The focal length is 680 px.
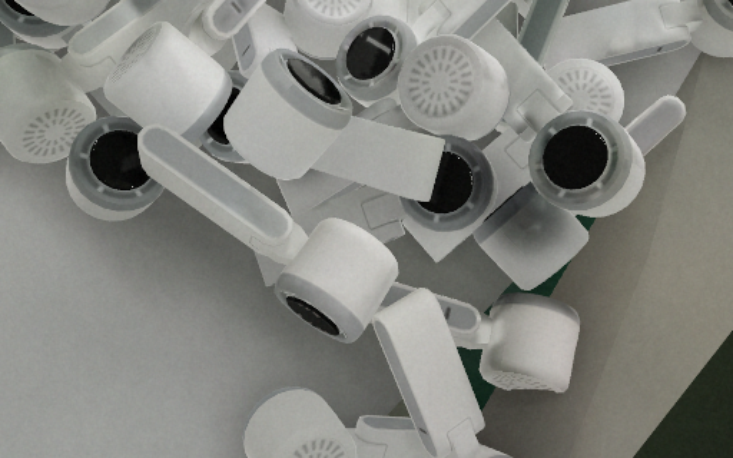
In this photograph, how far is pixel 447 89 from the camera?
393 millimetres

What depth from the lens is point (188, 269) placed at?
471 mm

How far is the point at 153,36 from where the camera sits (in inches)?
14.99

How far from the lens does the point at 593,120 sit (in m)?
0.384

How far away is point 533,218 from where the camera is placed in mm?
421

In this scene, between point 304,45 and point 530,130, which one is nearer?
point 530,130

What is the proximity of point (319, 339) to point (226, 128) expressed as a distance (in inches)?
6.44

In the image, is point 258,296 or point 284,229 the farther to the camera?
point 258,296

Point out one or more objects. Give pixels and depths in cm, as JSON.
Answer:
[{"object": "white gadget", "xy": [433, 86], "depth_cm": 39.7}]

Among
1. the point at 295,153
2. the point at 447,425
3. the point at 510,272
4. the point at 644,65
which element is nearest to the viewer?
the point at 295,153

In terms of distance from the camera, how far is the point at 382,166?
392 mm

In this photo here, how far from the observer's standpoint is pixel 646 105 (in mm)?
501

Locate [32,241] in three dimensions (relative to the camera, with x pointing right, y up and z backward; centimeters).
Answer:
(-23.2, -0.8, -47.3)

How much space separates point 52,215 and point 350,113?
0.781ft

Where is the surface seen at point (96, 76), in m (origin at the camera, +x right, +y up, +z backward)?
(-0.169, 0.096, -0.427)

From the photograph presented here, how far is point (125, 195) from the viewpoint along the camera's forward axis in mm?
405

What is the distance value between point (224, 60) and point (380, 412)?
0.260m

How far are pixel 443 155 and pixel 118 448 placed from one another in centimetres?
28.4
